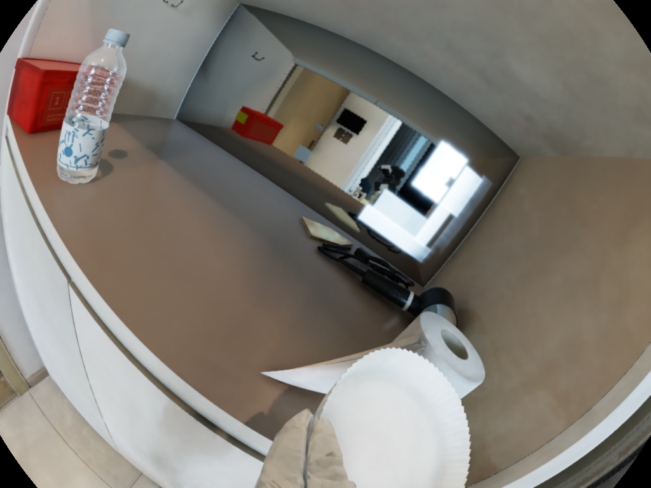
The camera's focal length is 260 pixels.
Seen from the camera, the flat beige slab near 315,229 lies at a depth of 0.52 metres.
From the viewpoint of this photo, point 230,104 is 0.61 metres away.
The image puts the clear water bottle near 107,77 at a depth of 0.17 metres.
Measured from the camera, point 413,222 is 0.60 metres away.
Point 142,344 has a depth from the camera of 0.15 metres.
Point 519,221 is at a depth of 0.39 metres.
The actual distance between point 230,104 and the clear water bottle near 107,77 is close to 0.49 metres.
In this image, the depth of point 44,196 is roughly 0.17 metres.
